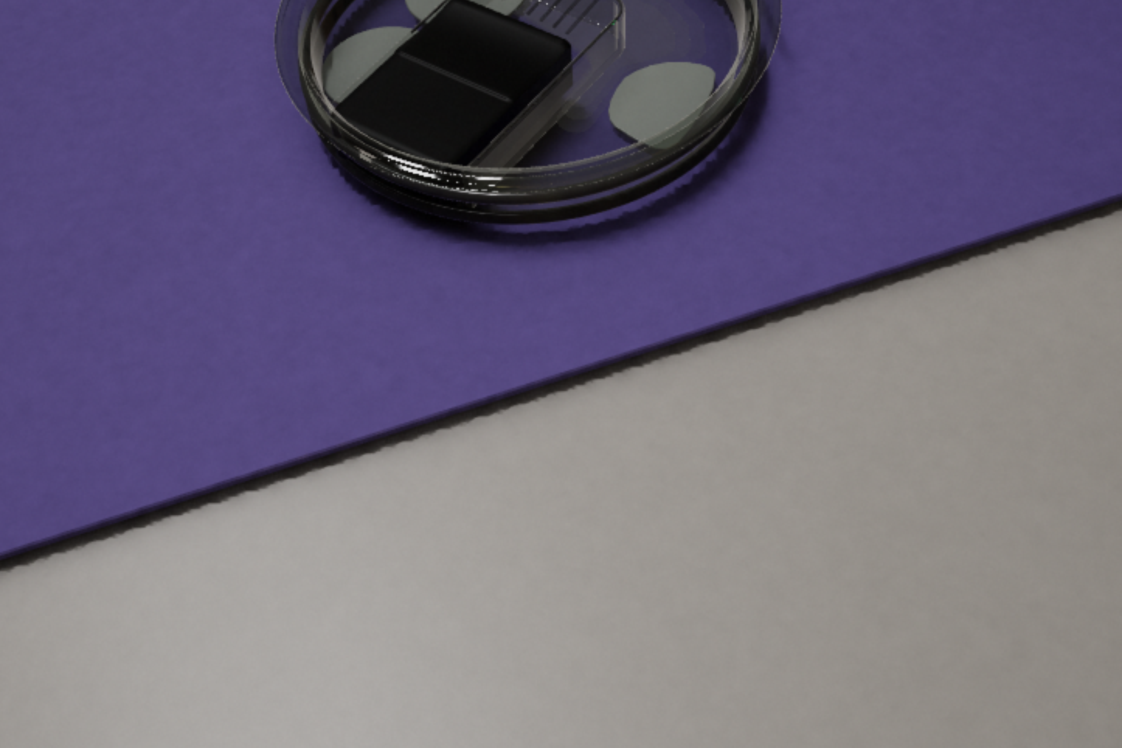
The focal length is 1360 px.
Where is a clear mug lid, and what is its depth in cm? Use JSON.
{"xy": [480, 93], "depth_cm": 21.4}
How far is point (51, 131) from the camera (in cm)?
23.6
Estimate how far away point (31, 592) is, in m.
0.189
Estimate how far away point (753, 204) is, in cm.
21.3
